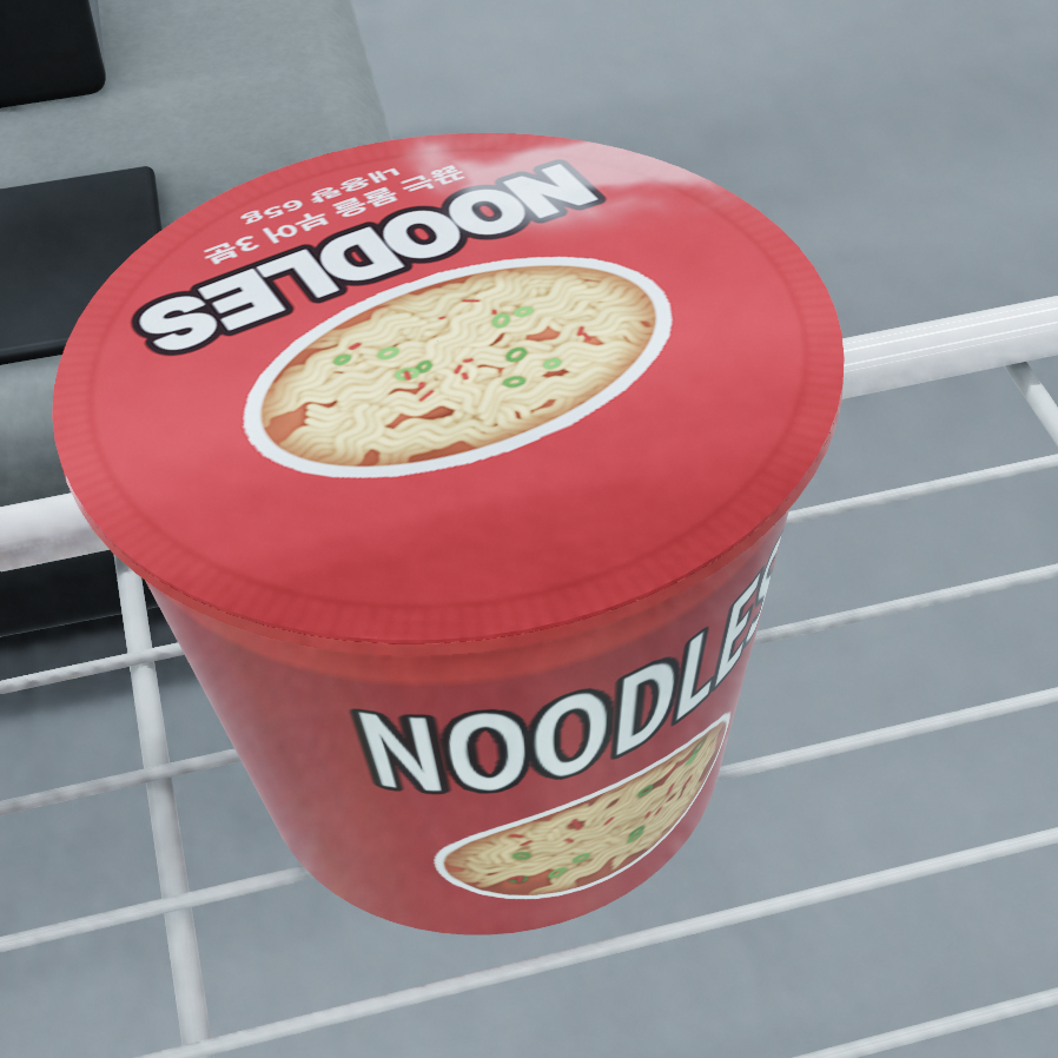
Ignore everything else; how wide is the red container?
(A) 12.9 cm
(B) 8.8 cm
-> (B)
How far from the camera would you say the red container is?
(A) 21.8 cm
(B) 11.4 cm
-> (A)
